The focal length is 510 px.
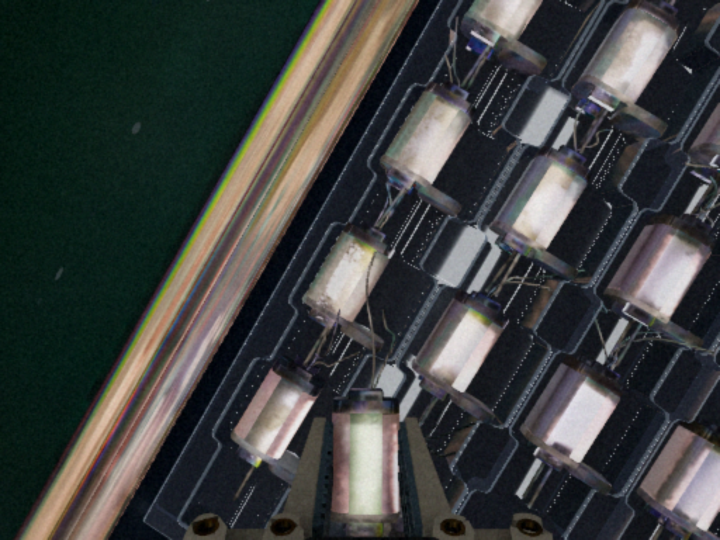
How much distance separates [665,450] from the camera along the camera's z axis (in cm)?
22.8

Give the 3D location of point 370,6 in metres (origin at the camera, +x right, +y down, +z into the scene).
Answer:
(0.005, -0.129, 0.250)

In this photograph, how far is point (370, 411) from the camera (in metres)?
0.18

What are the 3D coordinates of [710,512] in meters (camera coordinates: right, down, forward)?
(0.146, 0.101, 0.213)

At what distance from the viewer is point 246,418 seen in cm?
22.9

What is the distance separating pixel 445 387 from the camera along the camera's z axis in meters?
0.22

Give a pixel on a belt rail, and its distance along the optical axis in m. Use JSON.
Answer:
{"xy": [252, 194], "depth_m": 0.254}

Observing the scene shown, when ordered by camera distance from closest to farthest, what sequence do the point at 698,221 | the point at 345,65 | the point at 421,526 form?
the point at 421,526 → the point at 698,221 → the point at 345,65

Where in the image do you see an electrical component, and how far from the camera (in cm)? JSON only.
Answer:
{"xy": [331, 279], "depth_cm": 22.5}

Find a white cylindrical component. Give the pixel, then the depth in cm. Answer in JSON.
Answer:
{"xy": [370, 466], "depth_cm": 17.8}

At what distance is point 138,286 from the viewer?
0.866ft

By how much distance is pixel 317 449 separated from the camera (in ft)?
0.54

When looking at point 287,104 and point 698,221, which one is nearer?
point 698,221

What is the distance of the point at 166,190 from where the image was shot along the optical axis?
10.35 inches

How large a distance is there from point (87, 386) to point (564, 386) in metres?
0.23

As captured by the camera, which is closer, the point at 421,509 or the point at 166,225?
the point at 421,509

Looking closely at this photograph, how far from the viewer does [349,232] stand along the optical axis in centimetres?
22.5

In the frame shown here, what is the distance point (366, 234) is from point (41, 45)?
203 mm

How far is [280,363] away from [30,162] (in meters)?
0.17

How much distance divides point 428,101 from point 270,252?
0.10 m
